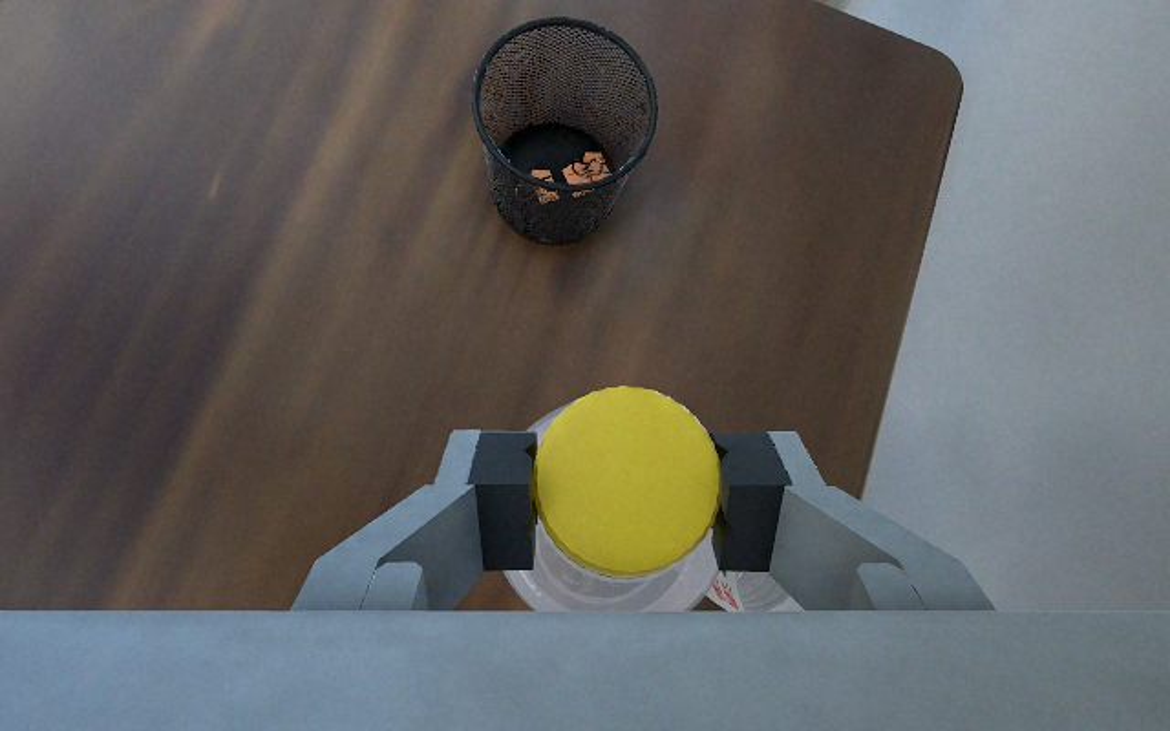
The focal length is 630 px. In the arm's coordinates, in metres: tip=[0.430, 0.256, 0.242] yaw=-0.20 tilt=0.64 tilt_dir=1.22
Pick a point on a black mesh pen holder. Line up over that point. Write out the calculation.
Black mesh pen holder: at (540, 141)
Where the gripper would land: (559, 459)
Gap right in the picture ≈ -0.005 m
Gap up in the picture ≈ 0.203 m
Picture right, in the arm's axes = (cos(yaw), sin(yaw)) = (cos(-0.20), sin(-0.20)) = (0.980, -0.199)
Picture up, in the arm's axes = (-sin(yaw), cos(yaw)) = (0.199, 0.980)
Move = gap right × picture right + gap up × picture up = -0.005 × (0.980, -0.199) + 0.203 × (0.199, 0.980) = (0.035, 0.200) m
Target = tip + move = (0.430, 0.256) + (0.035, 0.200) = (0.465, 0.456) m
Distance to move = √(0.035² + 0.200²) = 0.203 m
Lined up already (within 0.02 m)? 0.203 ≥ 0.02, so no
